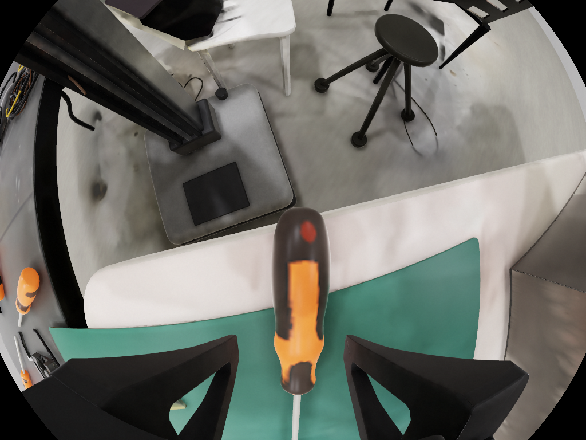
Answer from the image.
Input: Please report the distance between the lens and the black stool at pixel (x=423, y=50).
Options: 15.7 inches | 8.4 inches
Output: 15.7 inches
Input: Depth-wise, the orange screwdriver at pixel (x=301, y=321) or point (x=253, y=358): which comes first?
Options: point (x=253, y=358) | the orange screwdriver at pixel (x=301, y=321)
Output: the orange screwdriver at pixel (x=301, y=321)
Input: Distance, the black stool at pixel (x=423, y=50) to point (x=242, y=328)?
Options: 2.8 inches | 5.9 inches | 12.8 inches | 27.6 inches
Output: 27.6 inches
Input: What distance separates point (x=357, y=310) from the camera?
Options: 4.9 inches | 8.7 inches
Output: 4.9 inches
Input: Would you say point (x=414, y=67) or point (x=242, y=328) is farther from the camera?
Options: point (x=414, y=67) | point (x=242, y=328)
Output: point (x=414, y=67)
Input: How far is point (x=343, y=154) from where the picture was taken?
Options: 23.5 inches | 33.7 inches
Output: 33.7 inches
